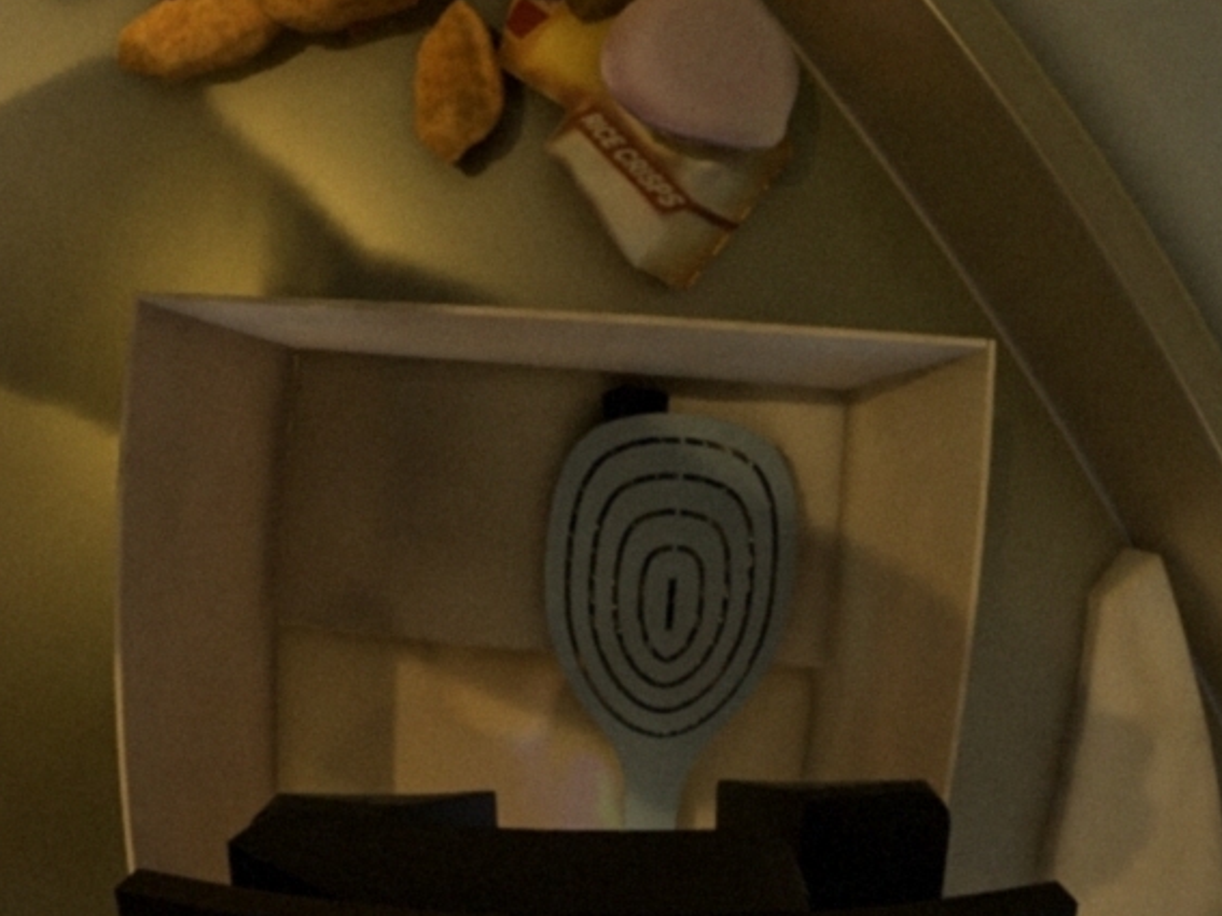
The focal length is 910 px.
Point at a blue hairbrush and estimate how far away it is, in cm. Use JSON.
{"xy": [658, 759], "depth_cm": 29.6}
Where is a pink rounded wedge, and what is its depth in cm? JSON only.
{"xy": [671, 42], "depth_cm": 31.4}
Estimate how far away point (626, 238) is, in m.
0.329
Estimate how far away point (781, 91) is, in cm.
32.2
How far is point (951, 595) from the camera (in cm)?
22.0
